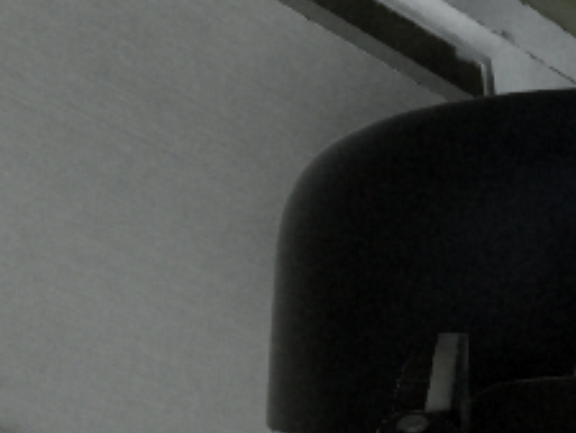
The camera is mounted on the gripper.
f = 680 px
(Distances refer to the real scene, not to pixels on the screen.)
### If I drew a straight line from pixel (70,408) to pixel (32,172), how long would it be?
around 21 cm

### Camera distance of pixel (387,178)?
around 20 cm

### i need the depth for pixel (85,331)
around 57 cm

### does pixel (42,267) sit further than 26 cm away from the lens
yes

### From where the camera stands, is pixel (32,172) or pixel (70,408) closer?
pixel (32,172)

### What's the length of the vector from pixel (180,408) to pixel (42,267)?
around 15 cm

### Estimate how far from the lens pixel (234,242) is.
around 50 cm

